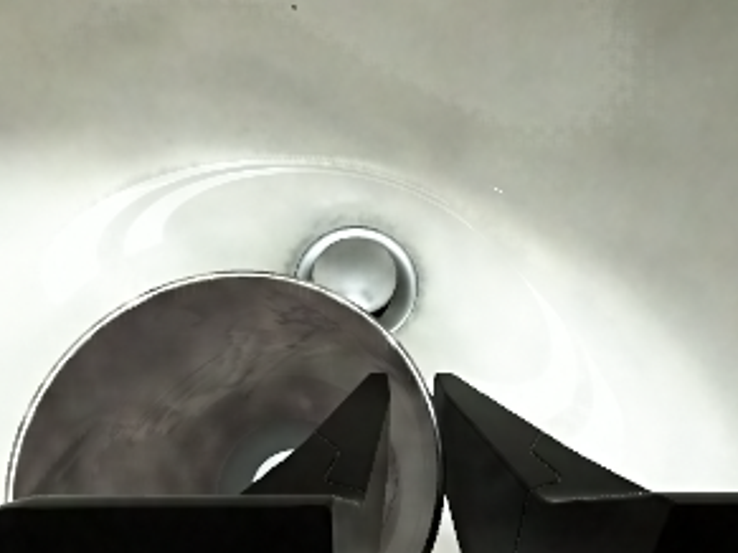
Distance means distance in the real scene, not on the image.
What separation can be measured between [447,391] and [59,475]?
0.081 meters

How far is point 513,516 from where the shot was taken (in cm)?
5.8

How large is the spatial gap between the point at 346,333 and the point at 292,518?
0.268 feet

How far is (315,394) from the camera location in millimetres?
175

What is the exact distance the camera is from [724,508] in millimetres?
32

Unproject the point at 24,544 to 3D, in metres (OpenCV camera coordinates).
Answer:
(-0.026, 0.021, 0.032)

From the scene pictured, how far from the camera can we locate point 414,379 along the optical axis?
0.091 m

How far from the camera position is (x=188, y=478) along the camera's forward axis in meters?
0.158

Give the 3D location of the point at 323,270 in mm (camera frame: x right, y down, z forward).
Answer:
(-20, 6, 212)

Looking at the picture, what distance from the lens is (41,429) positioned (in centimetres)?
8.7

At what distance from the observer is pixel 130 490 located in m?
0.122

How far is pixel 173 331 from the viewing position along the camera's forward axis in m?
0.112

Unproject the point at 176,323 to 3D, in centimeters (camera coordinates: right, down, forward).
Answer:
(-4.5, 1.5, 11.0)

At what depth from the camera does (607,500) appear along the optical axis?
3.9 cm
